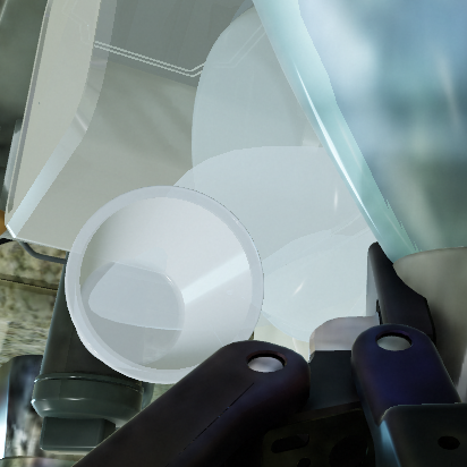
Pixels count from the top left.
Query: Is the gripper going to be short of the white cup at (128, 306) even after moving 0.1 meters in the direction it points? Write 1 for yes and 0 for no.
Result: 1
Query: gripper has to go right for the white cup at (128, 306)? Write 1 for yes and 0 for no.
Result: 0
